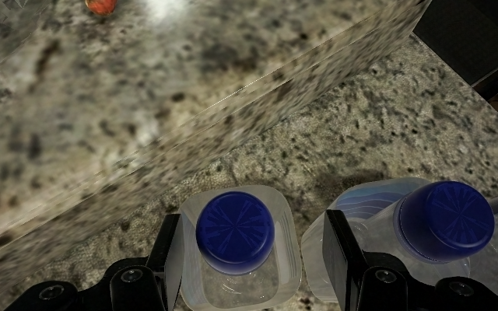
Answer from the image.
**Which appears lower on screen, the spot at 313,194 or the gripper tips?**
The gripper tips.

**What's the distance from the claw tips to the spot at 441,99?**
0.299 metres.

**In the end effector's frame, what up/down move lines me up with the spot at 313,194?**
Down: 0.058 metres.

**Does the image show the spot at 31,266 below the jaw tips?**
Yes.

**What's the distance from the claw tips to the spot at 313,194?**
0.181 metres.

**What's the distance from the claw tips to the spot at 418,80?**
0.300 metres.

